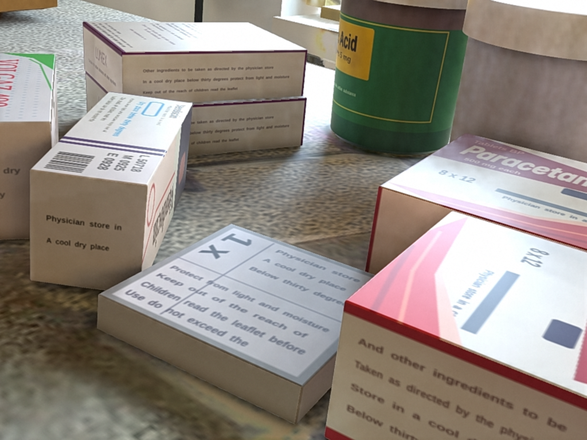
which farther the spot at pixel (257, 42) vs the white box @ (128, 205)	the spot at pixel (257, 42)
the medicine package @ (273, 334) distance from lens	20.1 cm
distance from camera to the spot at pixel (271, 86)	37.1 cm
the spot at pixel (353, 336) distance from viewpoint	16.8 cm
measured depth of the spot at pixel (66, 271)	23.3 cm
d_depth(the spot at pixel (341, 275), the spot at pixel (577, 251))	3.3 cm
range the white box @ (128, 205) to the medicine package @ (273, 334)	6.3 cm
